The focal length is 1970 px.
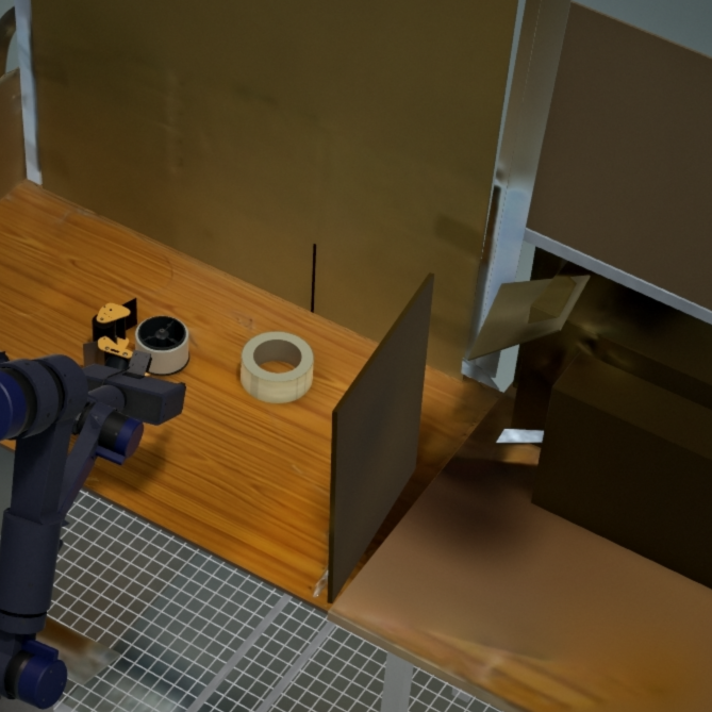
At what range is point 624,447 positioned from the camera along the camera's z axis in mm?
2798

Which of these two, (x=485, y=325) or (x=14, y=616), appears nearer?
(x=14, y=616)

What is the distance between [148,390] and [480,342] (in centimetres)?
51.0

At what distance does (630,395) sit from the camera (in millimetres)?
2800

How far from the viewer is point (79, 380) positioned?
7.920 ft

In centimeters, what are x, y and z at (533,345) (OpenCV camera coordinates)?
(26.4, -1.6, 293.4)

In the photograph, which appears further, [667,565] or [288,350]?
[288,350]

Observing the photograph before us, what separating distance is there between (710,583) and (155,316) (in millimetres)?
960

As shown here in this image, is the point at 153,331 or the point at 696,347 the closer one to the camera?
the point at 696,347

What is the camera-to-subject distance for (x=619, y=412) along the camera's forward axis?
2.774 m

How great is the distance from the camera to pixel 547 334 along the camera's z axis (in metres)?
2.855

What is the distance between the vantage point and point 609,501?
2.881 metres

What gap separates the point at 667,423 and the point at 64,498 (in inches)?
33.19

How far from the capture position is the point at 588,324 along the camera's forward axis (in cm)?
286.5

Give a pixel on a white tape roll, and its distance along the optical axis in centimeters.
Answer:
(251, 375), 307.3 centimeters

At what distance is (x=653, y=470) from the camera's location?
2.793m

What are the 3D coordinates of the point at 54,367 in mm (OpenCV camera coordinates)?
(-365, 14, 2391)

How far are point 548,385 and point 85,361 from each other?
0.727 meters
